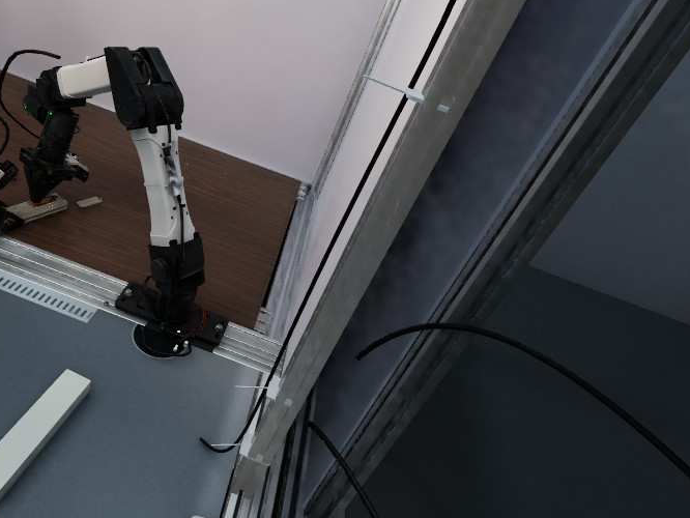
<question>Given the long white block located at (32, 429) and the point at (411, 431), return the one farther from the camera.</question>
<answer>The point at (411, 431).</answer>
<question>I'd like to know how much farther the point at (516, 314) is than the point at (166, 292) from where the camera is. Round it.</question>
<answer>59 cm.</answer>
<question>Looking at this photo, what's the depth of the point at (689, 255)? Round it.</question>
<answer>165 cm.</answer>
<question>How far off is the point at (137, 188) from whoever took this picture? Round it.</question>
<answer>113 cm.</answer>
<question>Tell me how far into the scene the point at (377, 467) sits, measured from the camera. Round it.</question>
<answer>80 cm.</answer>
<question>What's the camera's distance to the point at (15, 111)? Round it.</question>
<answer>118 cm.</answer>
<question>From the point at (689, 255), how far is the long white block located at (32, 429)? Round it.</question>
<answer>175 cm.</answer>
